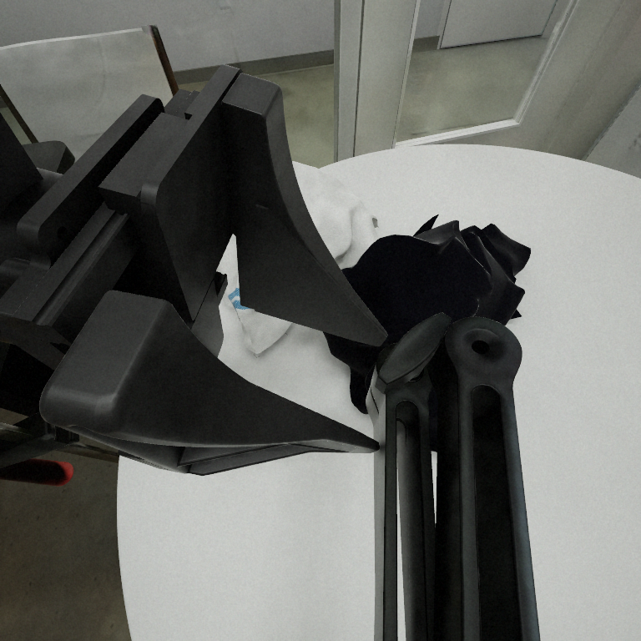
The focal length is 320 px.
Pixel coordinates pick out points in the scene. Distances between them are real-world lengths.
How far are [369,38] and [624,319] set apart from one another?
1077 millimetres

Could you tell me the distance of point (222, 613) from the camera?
260mm

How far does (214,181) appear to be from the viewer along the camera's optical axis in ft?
0.302

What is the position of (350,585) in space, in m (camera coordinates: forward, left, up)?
(0.266, -0.025, -0.223)

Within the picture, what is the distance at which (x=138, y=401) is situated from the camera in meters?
0.048

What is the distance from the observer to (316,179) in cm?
42.3

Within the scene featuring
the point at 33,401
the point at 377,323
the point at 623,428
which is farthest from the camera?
the point at 33,401

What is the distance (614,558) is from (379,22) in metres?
1.298

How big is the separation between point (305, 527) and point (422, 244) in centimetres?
26.6

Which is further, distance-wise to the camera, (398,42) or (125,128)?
(398,42)

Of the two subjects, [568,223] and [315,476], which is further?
[568,223]

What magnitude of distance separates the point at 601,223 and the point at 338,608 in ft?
1.970

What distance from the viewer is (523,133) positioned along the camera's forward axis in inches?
54.60

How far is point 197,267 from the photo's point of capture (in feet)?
0.312

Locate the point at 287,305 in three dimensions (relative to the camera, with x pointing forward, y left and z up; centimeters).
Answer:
(15.6, 1.6, 0.7)

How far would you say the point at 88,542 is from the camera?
0.876 m

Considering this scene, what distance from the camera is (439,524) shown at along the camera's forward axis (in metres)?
0.100

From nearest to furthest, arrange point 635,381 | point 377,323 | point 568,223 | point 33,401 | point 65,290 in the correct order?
point 65,290 < point 377,323 < point 635,381 < point 33,401 < point 568,223

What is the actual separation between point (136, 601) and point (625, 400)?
1.670 feet

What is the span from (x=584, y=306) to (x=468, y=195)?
0.241 metres

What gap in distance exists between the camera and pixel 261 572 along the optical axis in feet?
0.894

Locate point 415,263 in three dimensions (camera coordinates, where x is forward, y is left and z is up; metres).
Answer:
(0.239, -0.072, 0.043)

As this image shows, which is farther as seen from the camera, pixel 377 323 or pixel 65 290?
pixel 377 323
